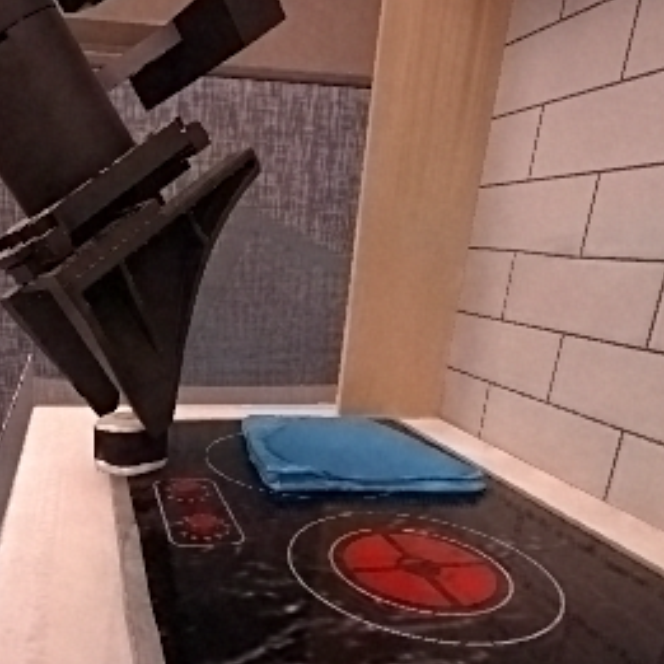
(1) Pixel (75, 436) and pixel (642, 538): which one is nearer to the camera?
Solution: From the camera's viewpoint, the closer of pixel (75, 436) and pixel (642, 538) is pixel (642, 538).
(2) the blue cloth at (372, 461) further from lens than pixel (517, 342)
Solution: No
(3) Give me the depth of pixel (298, 181).
Solution: The image puts pixel (298, 181) at a depth of 20.6 inches.
(4) Camera-to-pixel (611, 354) range?
Solution: Pixel (611, 354) appears at a camera distance of 13.1 inches.
(5) Please report the distance between the lens and pixel (540, 382).
Solution: The distance from the camera to pixel (540, 382) is 14.6 inches.
(6) I'm checking: pixel (222, 538) further than 4.8 inches from the camera?
Solution: Yes
(7) Please give distance of pixel (222, 538) from the blue cloth at (372, 461).
Solution: As the crow flies, pixel (222, 538) to the blue cloth at (372, 461) is 4.2 inches.
(8) Tell me the distance between pixel (298, 181) and pixel (75, 436).
Solution: The distance of pixel (298, 181) from pixel (75, 436) is about 11.0 inches.
